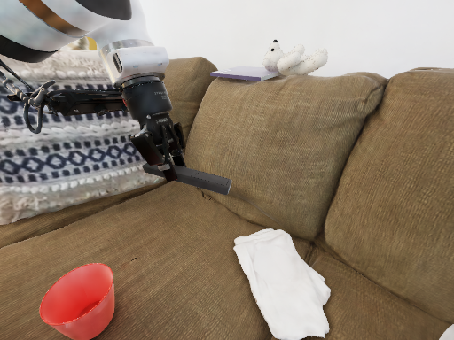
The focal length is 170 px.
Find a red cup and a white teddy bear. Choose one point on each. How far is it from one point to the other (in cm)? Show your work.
Red cup: at (92, 289), depth ≈ 28.3 cm
White teddy bear: at (304, 63), depth ≈ 47.9 cm
Offset in the image plane ≈ 66.2 cm
Depth offset = 47.9 − 28.3 = 19.6 cm
Total distance = √(offset in the image plane² + depth offset²) = √(66.2² + 19.6²) = 69.0 cm
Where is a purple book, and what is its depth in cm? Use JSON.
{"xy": [262, 73], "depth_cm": 53.9}
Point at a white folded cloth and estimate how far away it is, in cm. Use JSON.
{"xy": [268, 256], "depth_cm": 37.8}
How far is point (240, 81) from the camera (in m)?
0.591
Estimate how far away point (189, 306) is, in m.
0.302
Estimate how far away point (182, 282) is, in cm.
33.8
